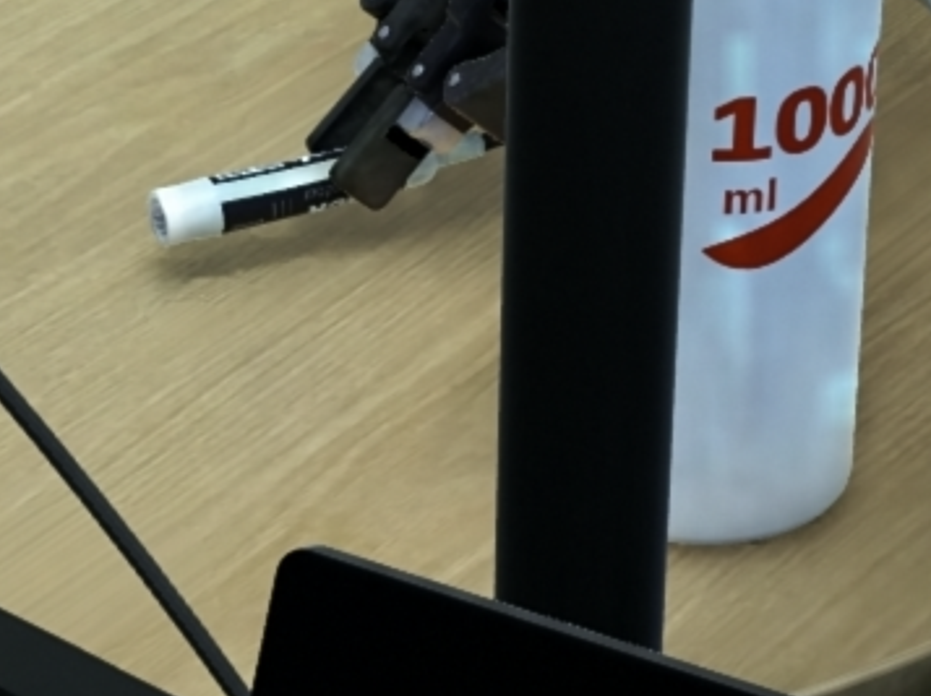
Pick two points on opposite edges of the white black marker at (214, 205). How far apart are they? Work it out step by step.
Real size ≈ 5.8 cm
Edge pixels: (149, 220), (331, 181)
Apparent size = √((331 − 149)² + (220 − 181)²) = 186 px
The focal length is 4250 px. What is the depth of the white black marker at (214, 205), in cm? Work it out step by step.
Distance from the camera = focal length × real size / apparent size = 4250 × 5.8 / 186 = 132.5 cm
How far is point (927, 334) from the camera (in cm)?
130.1
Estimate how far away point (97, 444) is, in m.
1.257
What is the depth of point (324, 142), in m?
1.347
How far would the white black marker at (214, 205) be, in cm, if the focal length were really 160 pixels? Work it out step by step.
Distance from the camera = focal length × real size / apparent size = 160 × 5.8 / 186 = 5.0 cm
